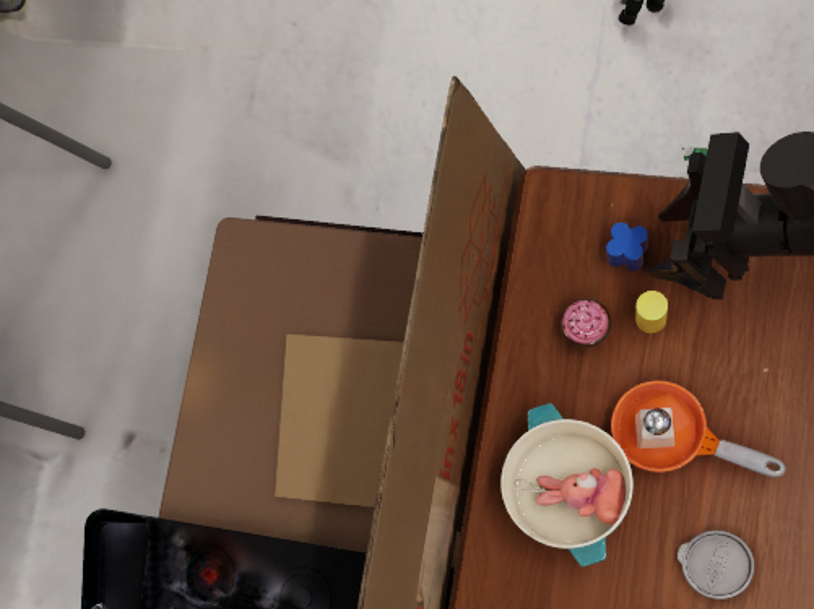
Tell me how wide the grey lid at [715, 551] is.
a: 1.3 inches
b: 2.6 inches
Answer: b: 2.6 inches
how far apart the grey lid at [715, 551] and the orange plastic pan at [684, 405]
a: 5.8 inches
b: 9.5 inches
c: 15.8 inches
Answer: a: 5.8 inches
